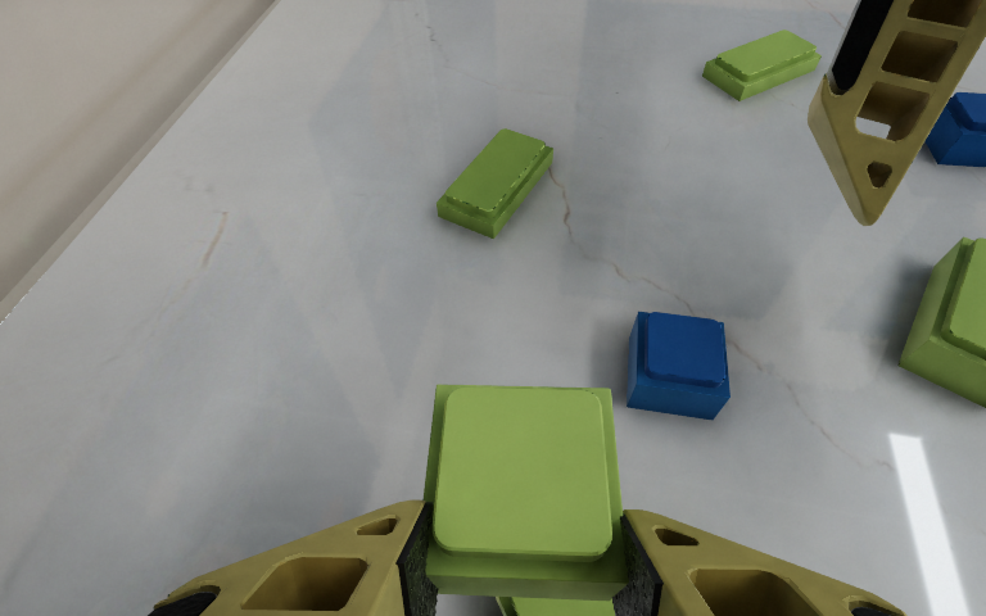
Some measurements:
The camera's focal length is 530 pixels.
Estimate the small green toy brick at [533, 501]'s real width, not how big it looks in the image. Use m. 0.032m
Tell me how long the green toy brick at [764, 59] is, end to end. Use m. 0.065m
The small green toy brick at [533, 501] is how far from the camera in m? 0.080m
Give your best guess for how wide the long green toy brick at [480, 199] is. Use m. 0.032m
